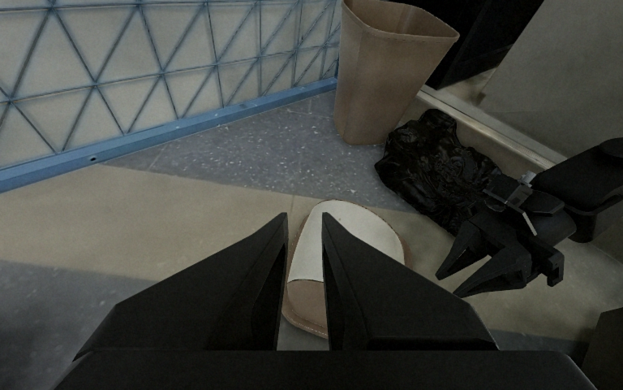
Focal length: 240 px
**Question:** What move do the gripper fingers need, in their own frame, to reach the brown bin at (380, 62)?
**Answer:** 5.0 in right, 2.2 in up, 16.3 in forward

**Question:** Is pixel (100, 296) still farther away than 10 in along the line the tool tip is pointing?
**Answer:** no

**Question:** vertical offset, wrist-cam image, gripper line to pixel (100, 296)
**Answer:** 8.8 in down

